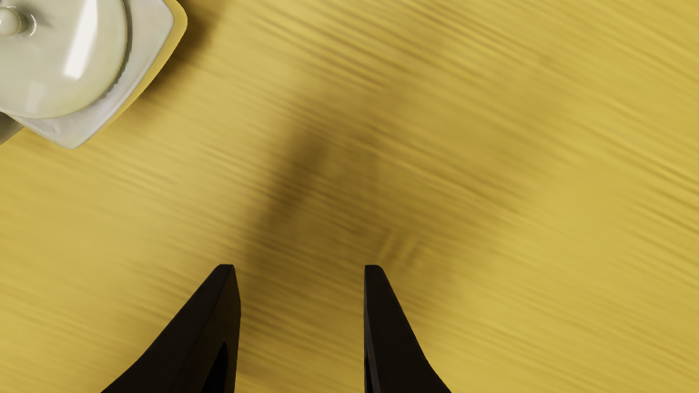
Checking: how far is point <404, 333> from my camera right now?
Depth: 9.5cm.
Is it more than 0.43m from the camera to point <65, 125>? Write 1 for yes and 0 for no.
0
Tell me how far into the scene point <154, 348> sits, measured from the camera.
Somewhere near 9.1cm.
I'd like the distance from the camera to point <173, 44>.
20.3cm.
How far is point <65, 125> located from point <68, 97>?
Somewhere around 1.4cm.
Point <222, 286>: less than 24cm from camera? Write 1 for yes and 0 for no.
1
